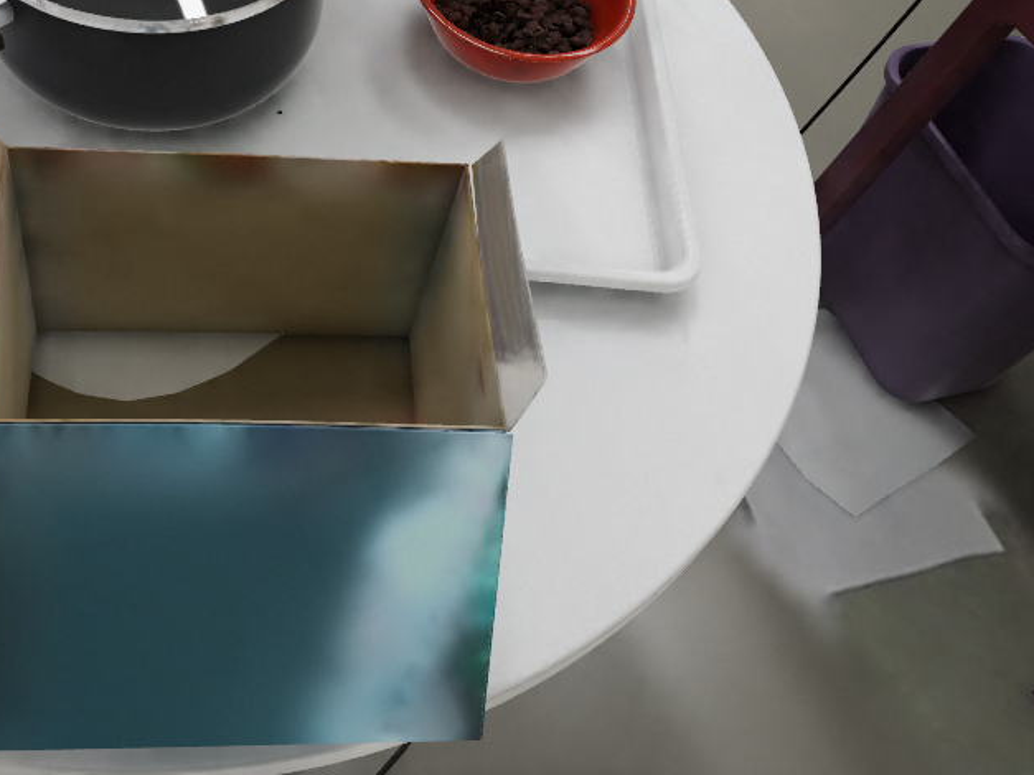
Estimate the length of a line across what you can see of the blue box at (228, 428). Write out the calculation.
Physical size ~ 28.2 cm
Opposite edges: (210, 746), (245, 153)
Size in pixels = sqrt((245 - 210)**2 + (746 - 153)**2) = 594 px
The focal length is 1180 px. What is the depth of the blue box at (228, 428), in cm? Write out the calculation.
Distance from the camera = focal length * physical size / size in pixels = 1180 * 28.2 / 594 = 56.0 cm
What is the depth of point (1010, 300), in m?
1.439
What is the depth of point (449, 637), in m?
0.523
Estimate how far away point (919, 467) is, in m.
1.610
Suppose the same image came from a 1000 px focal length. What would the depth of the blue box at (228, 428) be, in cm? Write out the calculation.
Distance from the camera = focal length * physical size / size in pixels = 1000 * 28.2 / 594 = 47.5 cm
